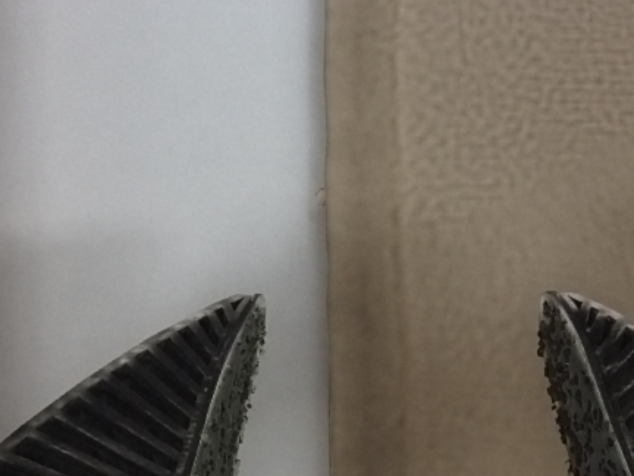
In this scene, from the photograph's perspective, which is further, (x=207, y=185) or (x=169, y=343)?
(x=207, y=185)

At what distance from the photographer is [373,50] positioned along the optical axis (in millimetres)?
191

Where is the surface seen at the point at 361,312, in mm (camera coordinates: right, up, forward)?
(8, -14, 185)

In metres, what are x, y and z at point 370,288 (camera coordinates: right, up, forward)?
(0.010, -0.009, 0.186)

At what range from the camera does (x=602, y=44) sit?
0.629 feet

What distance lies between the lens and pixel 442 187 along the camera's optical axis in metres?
0.19

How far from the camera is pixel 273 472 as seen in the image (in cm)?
18.6

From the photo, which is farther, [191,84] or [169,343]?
[191,84]

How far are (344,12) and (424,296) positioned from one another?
0.184 ft

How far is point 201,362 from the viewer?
13.5cm

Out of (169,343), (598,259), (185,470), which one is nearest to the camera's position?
(185,470)

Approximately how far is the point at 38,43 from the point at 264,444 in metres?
0.09

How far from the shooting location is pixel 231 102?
19.5 cm

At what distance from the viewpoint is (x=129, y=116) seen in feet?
0.64

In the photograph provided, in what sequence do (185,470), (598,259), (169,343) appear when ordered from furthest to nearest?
(598,259) → (169,343) → (185,470)

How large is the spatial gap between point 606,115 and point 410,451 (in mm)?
73

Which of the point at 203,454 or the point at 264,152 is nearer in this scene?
the point at 203,454

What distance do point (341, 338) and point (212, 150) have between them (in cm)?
4.4

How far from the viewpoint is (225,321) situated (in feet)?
0.48

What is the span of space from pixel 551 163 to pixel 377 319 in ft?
0.14

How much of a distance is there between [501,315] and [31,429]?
3.58 inches

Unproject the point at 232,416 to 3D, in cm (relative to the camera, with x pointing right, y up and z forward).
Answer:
(-1.2, -2.5, 14.2)

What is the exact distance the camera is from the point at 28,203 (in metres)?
0.19
